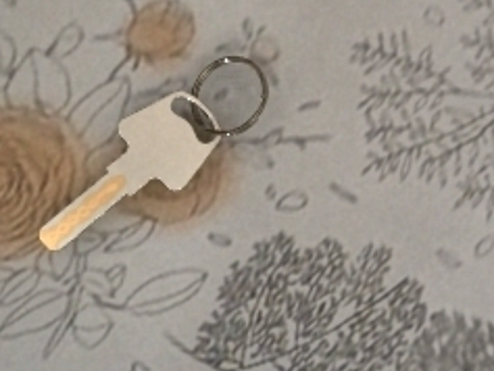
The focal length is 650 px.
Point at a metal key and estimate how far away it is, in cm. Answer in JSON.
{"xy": [157, 132], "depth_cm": 17.2}
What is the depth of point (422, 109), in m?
0.199
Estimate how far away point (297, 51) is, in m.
0.192
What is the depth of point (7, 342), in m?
0.155
